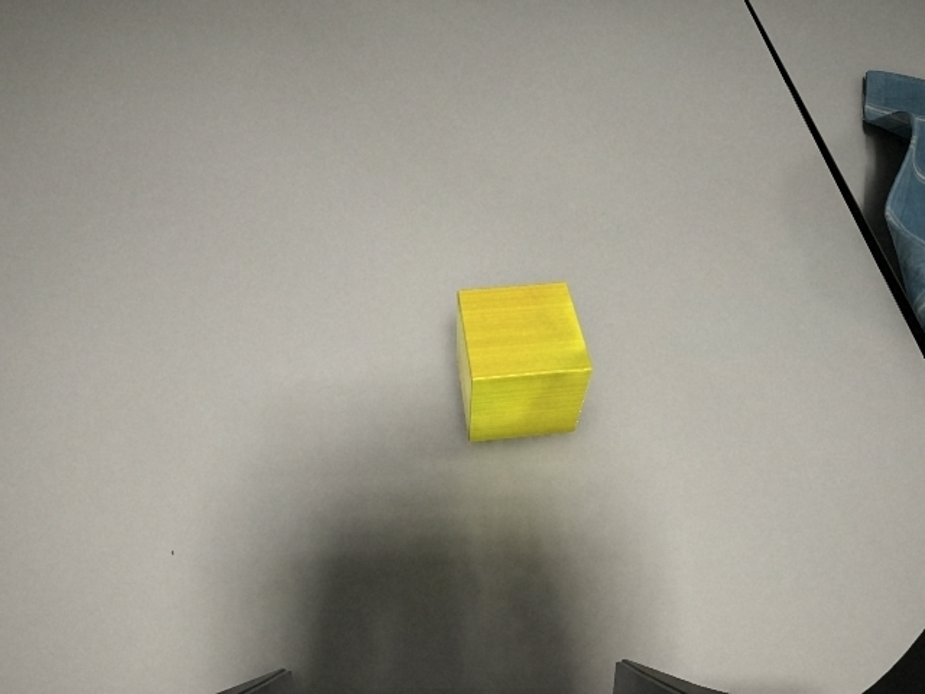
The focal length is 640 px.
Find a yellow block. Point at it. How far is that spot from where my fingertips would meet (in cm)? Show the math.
Where the fingertips would meet: at (454, 680), depth ≈ 14.8 cm
Yellow block: at (513, 386), depth ≈ 26.4 cm
Ahead = object depth − fingertip depth = 26.4 − 14.8 = 11.6 cm
Right of the fingertips ≈ 2.3 cm
Down from the fingertips ≈ -6.1 cm
Distance = √(ahead² + right² + down²) = √(11.6² + 2.3² + (-6.1)²) = 13.3 cm
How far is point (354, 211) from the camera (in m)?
0.397
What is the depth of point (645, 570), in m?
0.261
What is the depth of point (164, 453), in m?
0.291
